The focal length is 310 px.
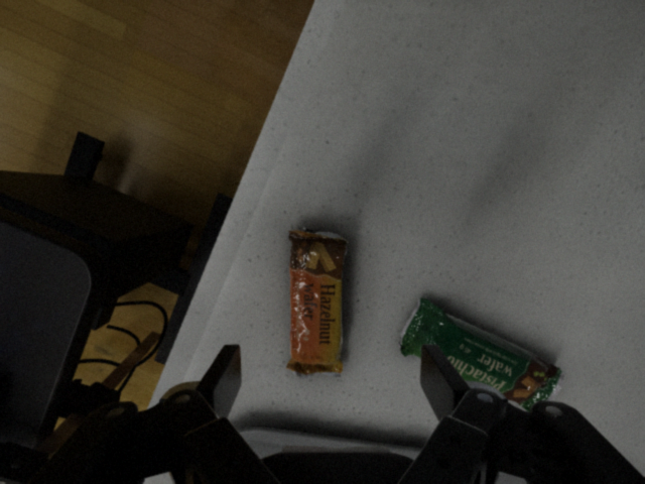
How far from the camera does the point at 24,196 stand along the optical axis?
2.062 feet

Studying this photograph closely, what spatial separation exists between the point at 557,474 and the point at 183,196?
1.16 meters

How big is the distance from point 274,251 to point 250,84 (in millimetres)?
957

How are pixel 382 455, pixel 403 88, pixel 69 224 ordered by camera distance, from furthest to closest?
pixel 69 224, pixel 403 88, pixel 382 455

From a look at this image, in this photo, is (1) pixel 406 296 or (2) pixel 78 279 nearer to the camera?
(1) pixel 406 296

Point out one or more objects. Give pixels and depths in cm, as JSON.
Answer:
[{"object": "orange packet", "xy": [324, 340], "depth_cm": 24.6}]

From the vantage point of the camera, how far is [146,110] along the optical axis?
104.5 centimetres

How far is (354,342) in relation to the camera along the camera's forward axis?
274 mm

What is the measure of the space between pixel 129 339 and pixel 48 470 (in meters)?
1.30

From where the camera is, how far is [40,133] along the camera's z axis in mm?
1053

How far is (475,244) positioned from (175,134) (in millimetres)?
1072

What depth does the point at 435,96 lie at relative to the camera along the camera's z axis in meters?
0.24

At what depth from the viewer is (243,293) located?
10.51 inches

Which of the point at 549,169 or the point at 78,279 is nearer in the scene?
the point at 549,169

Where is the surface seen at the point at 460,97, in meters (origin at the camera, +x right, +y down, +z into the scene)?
(0.107, -0.113, 0.245)

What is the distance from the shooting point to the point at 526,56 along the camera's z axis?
9.49 inches

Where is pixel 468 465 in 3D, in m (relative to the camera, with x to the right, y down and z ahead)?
(0.034, 0.052, 0.073)

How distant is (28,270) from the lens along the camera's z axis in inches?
11.73
